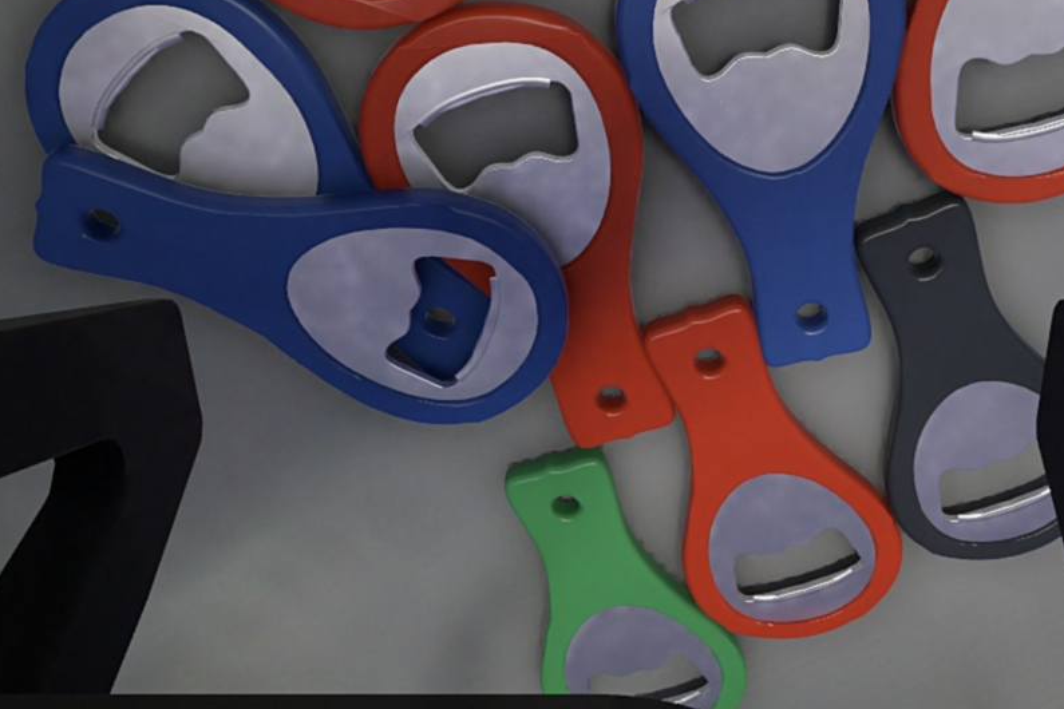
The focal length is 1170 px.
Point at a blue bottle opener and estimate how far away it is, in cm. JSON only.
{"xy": [170, 233], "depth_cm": 20.5}
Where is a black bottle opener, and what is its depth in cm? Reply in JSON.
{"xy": [972, 372], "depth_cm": 23.8}
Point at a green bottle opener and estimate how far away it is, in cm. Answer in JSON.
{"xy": [635, 602], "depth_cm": 26.6}
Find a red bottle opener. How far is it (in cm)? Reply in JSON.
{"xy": [578, 201], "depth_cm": 21.4}
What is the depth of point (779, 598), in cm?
26.9
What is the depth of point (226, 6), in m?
0.19
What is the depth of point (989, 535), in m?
0.26
